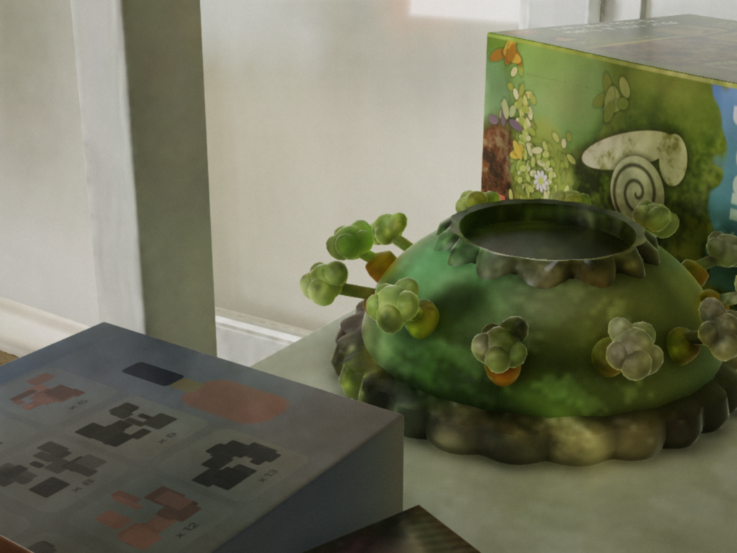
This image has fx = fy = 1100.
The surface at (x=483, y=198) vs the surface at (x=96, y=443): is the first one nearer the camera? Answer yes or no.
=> no
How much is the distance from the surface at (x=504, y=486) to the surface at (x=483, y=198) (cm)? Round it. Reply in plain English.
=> The distance is about 20 cm.
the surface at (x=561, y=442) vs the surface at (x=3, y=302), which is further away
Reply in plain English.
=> The surface at (x=3, y=302), it's more distant.
